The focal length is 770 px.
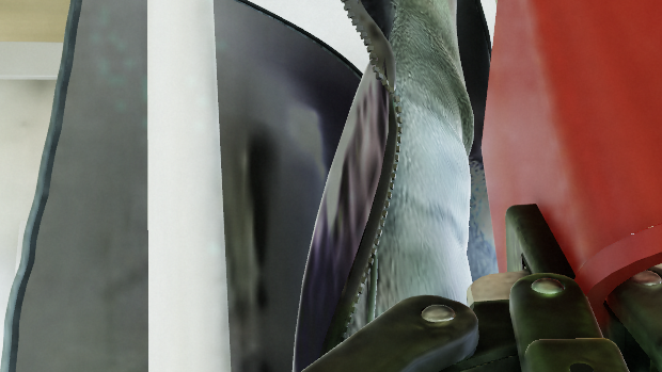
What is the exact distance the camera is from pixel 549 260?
0.443 feet

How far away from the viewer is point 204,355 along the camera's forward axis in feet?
1.238

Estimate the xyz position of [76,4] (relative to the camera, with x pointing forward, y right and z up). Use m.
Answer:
(0.656, -0.213, 0.153)

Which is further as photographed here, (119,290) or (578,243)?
(119,290)

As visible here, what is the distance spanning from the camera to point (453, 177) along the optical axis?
0.391 metres

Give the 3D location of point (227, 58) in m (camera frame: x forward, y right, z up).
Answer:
(0.750, -0.099, 0.125)

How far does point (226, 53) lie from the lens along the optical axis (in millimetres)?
751

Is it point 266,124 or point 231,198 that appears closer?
point 231,198

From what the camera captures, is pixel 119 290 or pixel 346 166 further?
pixel 119 290

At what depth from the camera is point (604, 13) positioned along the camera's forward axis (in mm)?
137

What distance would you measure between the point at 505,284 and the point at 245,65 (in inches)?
25.53

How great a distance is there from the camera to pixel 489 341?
0.388ft

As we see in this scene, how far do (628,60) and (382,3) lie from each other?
0.909ft

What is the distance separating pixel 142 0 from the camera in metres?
0.708

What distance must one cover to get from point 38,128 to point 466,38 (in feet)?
4.282

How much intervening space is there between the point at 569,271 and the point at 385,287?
21.2cm

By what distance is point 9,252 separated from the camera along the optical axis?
1560 millimetres

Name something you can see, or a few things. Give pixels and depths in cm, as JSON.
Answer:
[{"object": "white stand", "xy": [178, 310], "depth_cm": 38.4}]
